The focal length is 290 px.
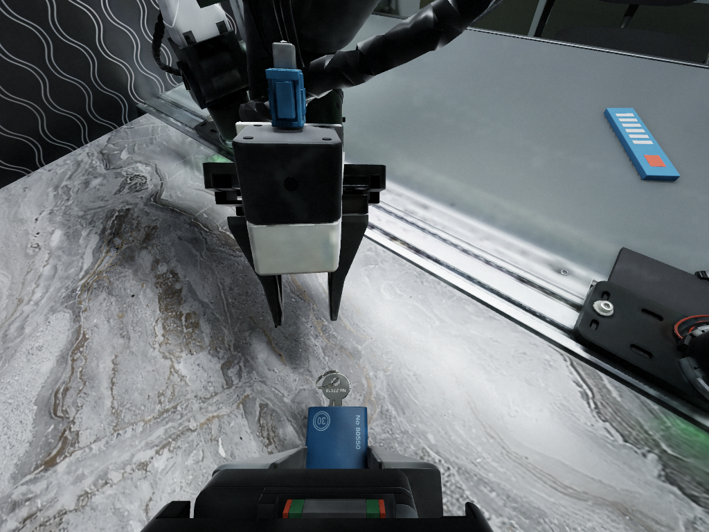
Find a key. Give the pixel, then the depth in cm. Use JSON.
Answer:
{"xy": [340, 391], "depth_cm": 19.0}

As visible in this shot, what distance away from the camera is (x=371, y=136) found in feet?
1.482

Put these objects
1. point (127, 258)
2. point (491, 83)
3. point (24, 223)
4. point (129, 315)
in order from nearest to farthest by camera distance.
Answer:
point (129, 315) → point (127, 258) → point (24, 223) → point (491, 83)

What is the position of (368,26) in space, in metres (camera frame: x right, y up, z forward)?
(0.033, 0.591, 0.714)

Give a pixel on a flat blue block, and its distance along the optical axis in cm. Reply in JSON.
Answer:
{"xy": [637, 135], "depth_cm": 38.6}

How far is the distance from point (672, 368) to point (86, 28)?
0.879m

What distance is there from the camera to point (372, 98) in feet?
1.698

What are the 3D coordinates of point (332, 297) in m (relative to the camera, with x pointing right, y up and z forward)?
(-0.015, -0.021, 0.193)

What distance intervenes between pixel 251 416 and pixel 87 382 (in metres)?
0.169

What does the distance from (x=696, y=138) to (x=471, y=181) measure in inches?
12.26

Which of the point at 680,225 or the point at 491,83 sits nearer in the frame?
the point at 680,225

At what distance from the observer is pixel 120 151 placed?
496 millimetres

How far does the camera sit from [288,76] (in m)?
0.083

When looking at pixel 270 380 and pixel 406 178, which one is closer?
pixel 270 380

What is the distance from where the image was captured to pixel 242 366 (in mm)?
270

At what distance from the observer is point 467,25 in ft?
0.254

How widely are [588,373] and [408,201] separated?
0.247 meters

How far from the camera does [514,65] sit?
54.1cm

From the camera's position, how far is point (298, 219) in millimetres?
92
